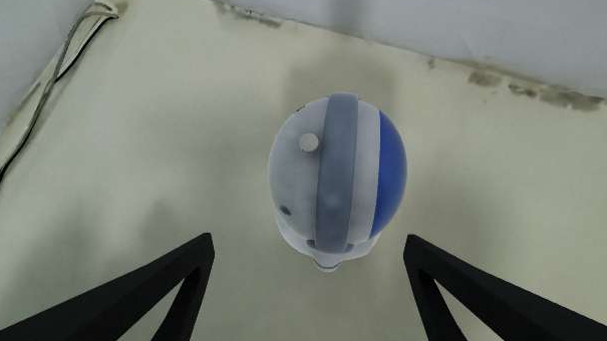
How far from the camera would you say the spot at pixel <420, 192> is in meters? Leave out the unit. 0.284
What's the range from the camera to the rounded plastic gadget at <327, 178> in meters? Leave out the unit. 0.118
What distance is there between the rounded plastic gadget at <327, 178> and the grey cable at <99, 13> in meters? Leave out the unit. 0.571
